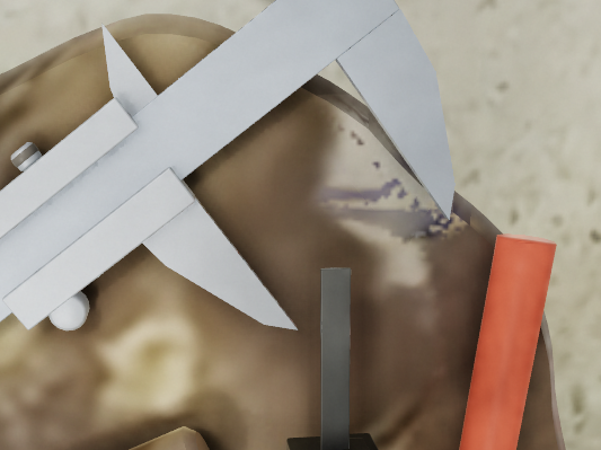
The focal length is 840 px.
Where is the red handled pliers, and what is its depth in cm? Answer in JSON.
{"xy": [529, 266], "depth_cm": 16.9}
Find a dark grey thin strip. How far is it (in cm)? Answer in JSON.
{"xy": [329, 334], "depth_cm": 15.9}
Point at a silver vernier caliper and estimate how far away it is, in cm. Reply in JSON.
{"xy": [142, 155], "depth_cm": 16.8}
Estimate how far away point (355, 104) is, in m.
0.177
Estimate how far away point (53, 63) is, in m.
0.170
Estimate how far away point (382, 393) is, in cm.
18.9
